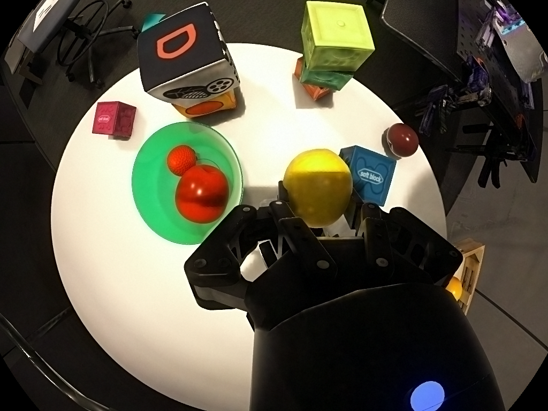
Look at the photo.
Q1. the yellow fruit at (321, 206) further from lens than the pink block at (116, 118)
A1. no

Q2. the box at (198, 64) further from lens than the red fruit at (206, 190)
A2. no

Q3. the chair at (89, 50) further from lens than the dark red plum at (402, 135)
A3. yes

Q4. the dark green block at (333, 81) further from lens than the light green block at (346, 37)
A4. yes

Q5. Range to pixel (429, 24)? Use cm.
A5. Somewhere near 20.6 cm.

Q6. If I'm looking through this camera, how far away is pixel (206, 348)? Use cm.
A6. Depth: 39.1 cm.

